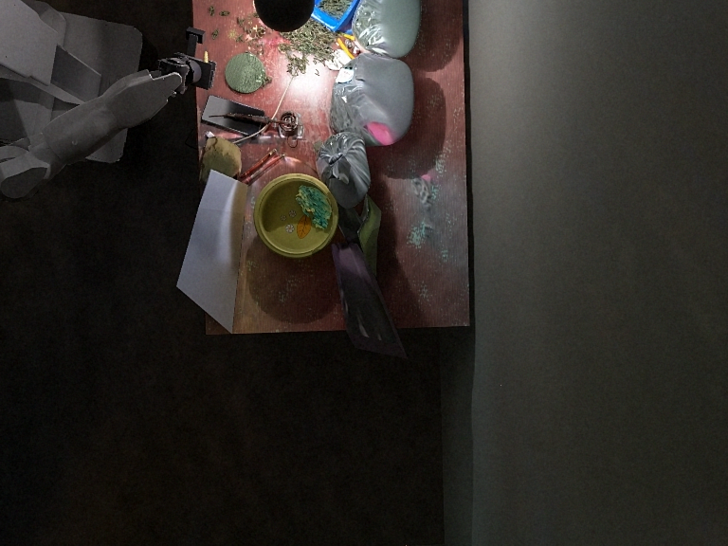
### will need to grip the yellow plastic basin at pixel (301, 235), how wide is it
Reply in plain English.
0.8 feet

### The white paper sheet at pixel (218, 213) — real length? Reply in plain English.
Maybe 1.3 feet.

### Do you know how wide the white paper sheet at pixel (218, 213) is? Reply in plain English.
About 0.5 feet, judging by the image.

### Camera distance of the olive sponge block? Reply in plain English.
5.8 feet, roughly.

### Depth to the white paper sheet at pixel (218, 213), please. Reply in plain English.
Estimated at 5.7 feet.

